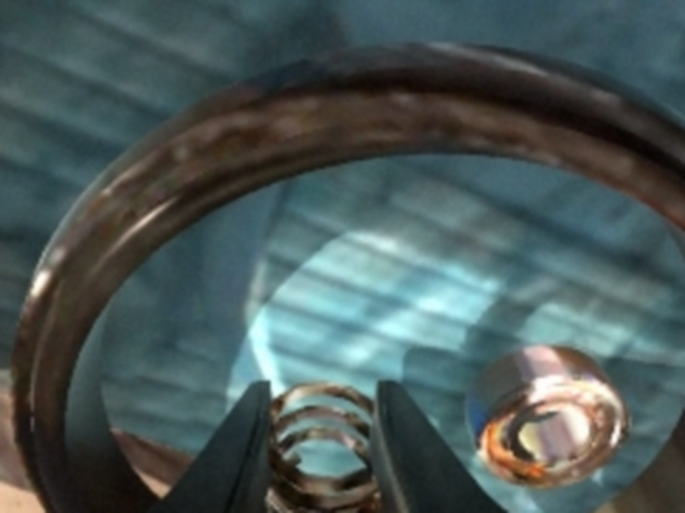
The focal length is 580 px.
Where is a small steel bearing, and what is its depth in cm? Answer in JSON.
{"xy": [576, 393], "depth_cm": 12.2}
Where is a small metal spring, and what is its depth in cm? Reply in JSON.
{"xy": [288, 494], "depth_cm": 8.2}
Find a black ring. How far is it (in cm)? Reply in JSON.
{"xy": [303, 131], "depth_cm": 8.4}
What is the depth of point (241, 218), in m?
0.115
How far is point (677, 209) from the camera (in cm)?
8.9
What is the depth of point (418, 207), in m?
0.114
